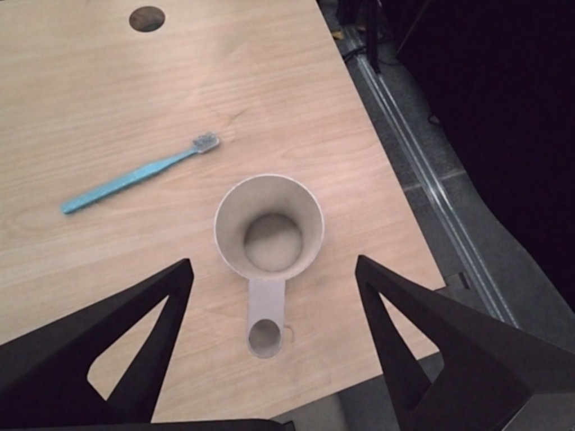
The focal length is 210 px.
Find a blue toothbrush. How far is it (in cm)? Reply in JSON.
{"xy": [78, 203], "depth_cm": 23.1}
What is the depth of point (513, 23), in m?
0.64
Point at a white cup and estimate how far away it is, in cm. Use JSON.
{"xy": [264, 229], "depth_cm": 23.7}
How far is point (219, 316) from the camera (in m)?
0.22
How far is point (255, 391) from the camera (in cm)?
20.2
